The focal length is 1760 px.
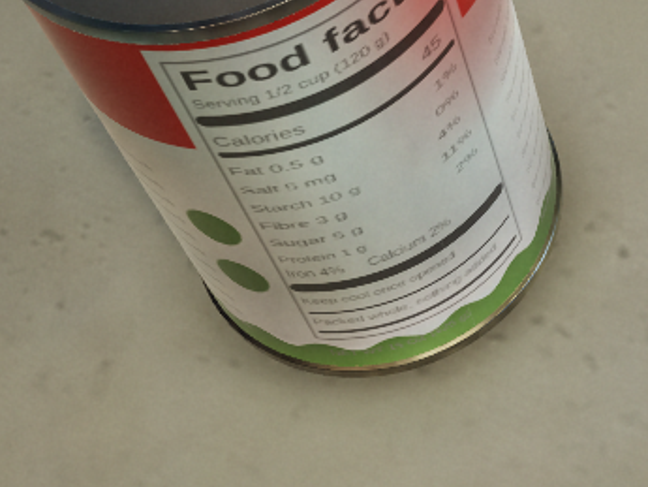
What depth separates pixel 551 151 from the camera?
34.4 cm

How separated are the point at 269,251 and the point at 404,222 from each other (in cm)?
2.4

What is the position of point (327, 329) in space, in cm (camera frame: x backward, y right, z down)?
(-32.4, 0.1, 1.6)

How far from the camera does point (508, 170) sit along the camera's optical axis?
311 mm

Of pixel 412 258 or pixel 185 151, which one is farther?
pixel 412 258

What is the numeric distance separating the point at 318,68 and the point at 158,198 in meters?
0.058

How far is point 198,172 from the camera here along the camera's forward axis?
0.928ft

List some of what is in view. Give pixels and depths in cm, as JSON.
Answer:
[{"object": "food can", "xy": [382, 81], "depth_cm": 26.8}]

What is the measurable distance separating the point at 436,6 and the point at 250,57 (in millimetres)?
32

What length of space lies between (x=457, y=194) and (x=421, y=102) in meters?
0.028

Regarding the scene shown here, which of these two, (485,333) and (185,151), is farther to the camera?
(485,333)

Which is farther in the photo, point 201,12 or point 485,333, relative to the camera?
point 485,333

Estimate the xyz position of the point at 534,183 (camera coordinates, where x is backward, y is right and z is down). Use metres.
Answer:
(-0.326, 0.039, -0.011)

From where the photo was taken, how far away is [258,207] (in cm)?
28.9

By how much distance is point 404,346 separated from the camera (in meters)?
0.331

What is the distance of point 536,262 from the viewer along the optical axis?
33.8 cm

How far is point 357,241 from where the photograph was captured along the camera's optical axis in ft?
0.978

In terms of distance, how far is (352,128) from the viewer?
0.896 feet
